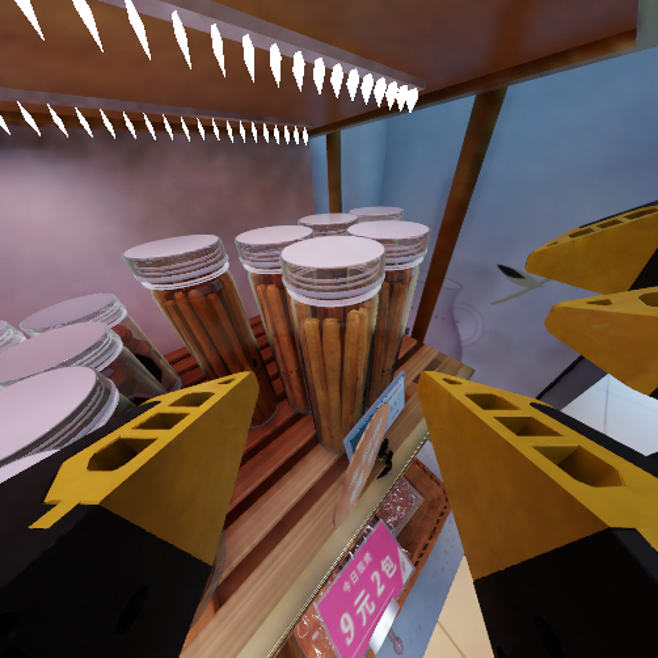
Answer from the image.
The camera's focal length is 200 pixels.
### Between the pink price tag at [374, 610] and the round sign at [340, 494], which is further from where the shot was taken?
The pink price tag

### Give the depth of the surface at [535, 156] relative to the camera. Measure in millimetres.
Around 346 mm

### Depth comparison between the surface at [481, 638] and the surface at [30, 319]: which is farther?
The surface at [481, 638]

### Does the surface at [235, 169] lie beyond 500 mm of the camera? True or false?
False

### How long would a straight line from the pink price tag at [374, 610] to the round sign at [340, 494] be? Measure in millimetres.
Around 357 mm

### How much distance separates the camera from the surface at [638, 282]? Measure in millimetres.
Around 133 mm

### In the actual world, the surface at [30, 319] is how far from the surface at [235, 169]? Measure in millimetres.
Around 311 mm

